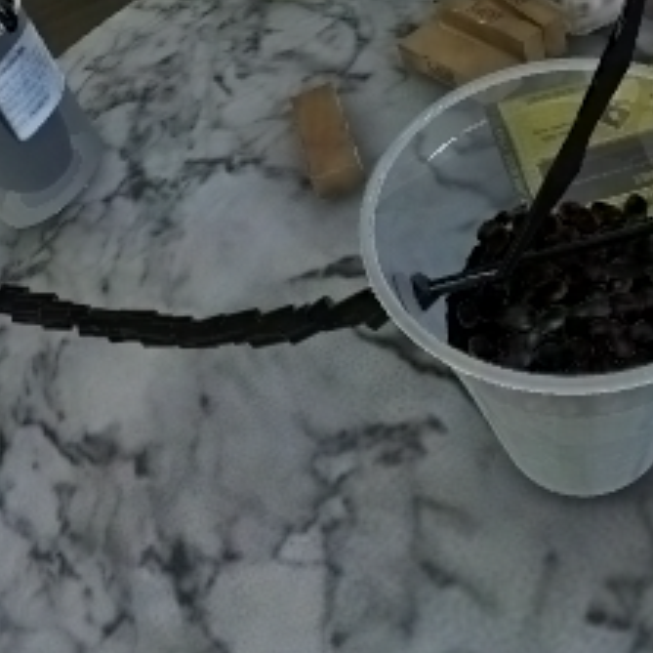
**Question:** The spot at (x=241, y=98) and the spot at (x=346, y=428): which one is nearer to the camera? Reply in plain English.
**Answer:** In this photo, of the spot at (x=241, y=98) and the spot at (x=346, y=428), the one closer to the camera is the spot at (x=346, y=428).

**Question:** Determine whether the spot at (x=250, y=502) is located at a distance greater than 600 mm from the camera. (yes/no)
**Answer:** no

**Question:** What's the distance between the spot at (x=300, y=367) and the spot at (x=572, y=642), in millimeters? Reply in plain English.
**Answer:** Straight-line distance, the spot at (x=300, y=367) to the spot at (x=572, y=642): 156 mm.

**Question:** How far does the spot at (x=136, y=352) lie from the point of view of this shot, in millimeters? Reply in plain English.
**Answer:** As far as I can tell, the spot at (x=136, y=352) is 335 mm from the camera.

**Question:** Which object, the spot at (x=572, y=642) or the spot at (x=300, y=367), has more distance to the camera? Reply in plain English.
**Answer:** Between the spot at (x=300, y=367) and the spot at (x=572, y=642), the one that lies farther from the camera is the spot at (x=300, y=367).

